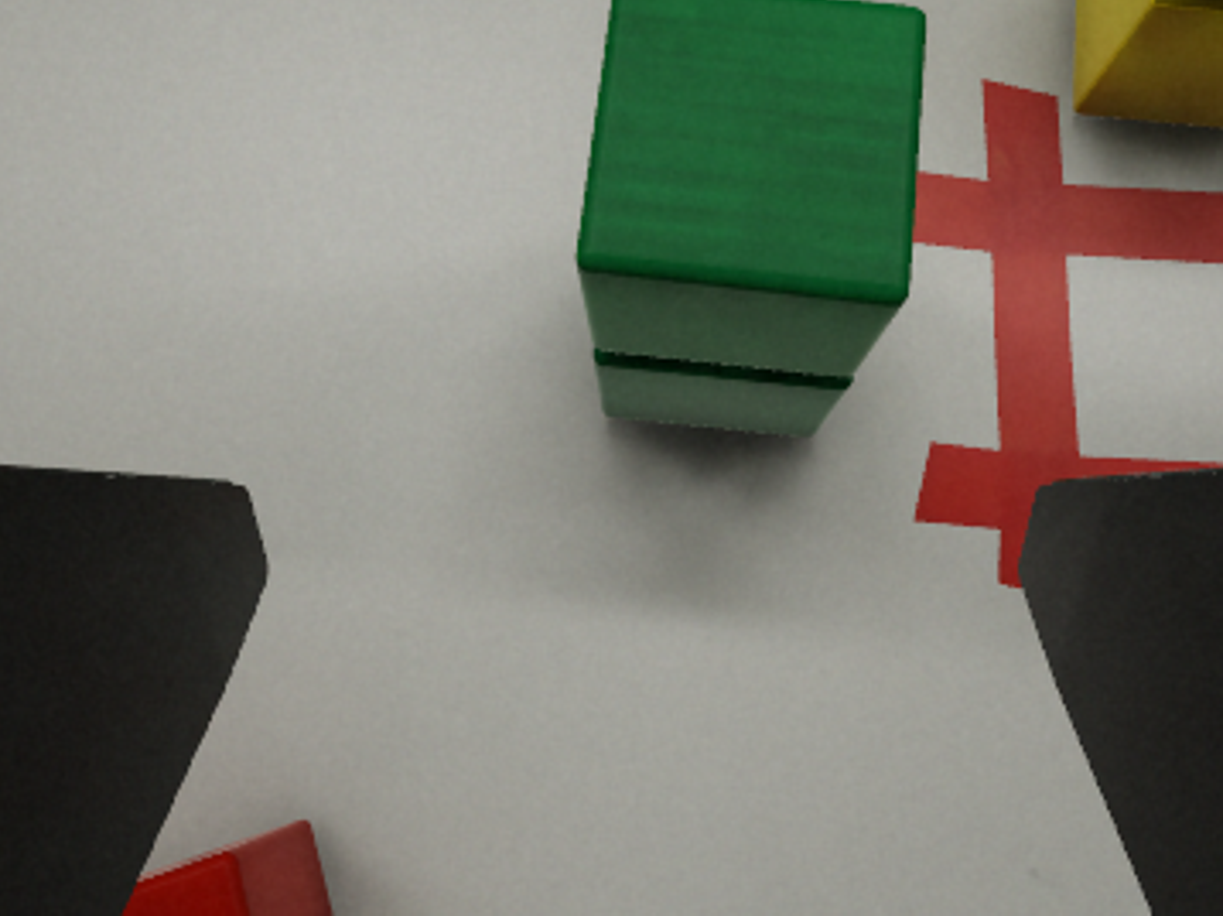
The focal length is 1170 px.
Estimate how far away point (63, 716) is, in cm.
7.8
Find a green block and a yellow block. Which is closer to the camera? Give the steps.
Green block: at (698, 227), depth ≈ 17.4 cm
Yellow block: at (1142, 32), depth ≈ 24.9 cm
Compare the depths: 17.4 < 24.9
Closer to the camera: green block
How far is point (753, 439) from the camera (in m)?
0.268
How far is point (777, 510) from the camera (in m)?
0.264
